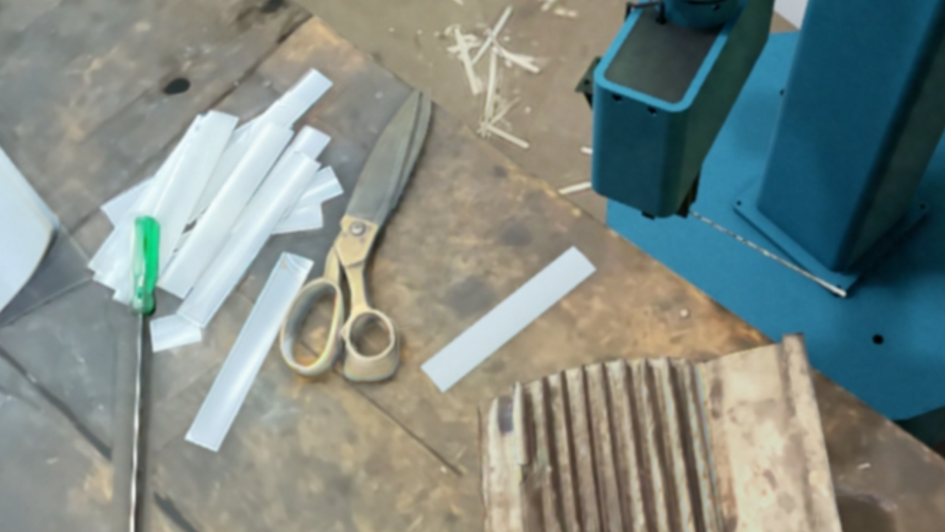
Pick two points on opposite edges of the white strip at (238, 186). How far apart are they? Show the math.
Physical size ≈ 14.4 cm
Endpoints: (169, 291), (280, 125)
Size in the image = √((280 − 169)² + (291 − 125)²) = 200 px
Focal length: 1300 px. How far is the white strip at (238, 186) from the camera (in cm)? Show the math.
Depth = focal length × physical size / size in the image = 1300 × 14.4 / 200 = 93.6 cm
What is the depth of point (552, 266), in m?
0.90
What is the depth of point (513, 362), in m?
0.86
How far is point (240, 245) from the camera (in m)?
0.91
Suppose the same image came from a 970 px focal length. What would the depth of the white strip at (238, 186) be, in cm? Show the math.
Depth = focal length × physical size / size in the image = 970 × 14.4 / 200 = 69.8 cm
